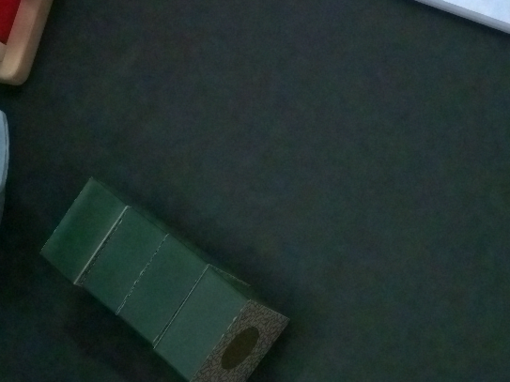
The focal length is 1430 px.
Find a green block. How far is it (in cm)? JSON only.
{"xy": [161, 308], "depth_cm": 53.5}
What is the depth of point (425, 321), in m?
0.525
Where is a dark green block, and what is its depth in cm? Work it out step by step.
Location: (225, 358)
Edge pixels: (185, 380), (252, 289)
Size in the image = sqrt((252 - 185)^2 + (380 - 289)^2) = 113 px
Physical size: about 4.4 cm
Distance = focal length * physical size / size in the image = 1430 * 4.4 / 113 = 55.7 cm
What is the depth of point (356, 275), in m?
0.544
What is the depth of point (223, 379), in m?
0.535
